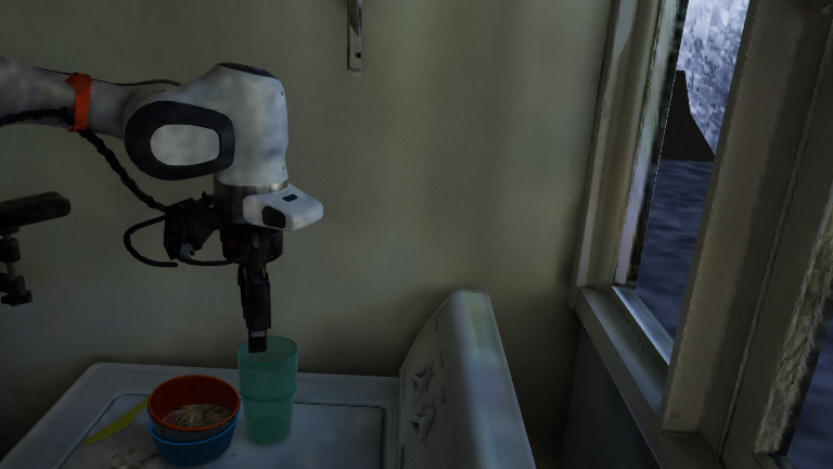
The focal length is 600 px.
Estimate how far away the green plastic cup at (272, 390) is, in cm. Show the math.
True size: about 8.0 cm
Opposite edges: (238, 390), (296, 390)
Size in pixels = 296 - 238 = 58 px
Distance = focal length * true size / size in pixels = 600 * 8.0 / 58 = 82.8 cm
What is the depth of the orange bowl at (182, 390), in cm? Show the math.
True size: about 12.1 cm
Opposite edges: (148, 403), (239, 403)
Size in pixels = 239 - 148 = 91 px
Distance = focal length * true size / size in pixels = 600 * 12.1 / 91 = 79.8 cm
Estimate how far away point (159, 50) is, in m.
0.939
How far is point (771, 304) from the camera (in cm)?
56.8
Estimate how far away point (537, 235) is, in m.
1.043
